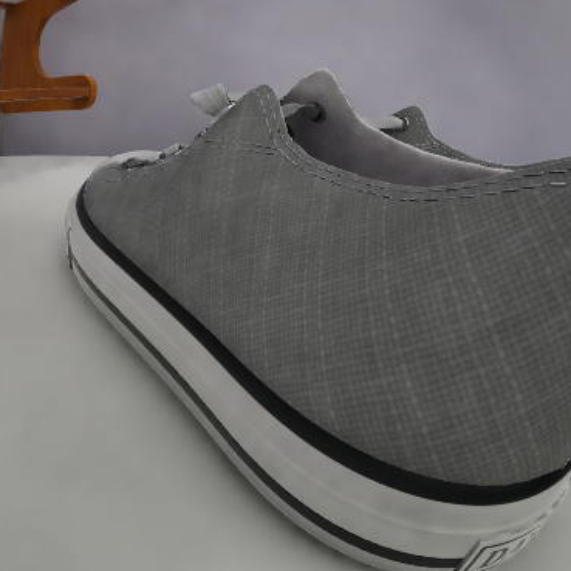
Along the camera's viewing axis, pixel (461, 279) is 49 mm out.
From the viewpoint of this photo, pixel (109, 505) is 65 mm away.
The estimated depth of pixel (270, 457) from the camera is 65 mm.
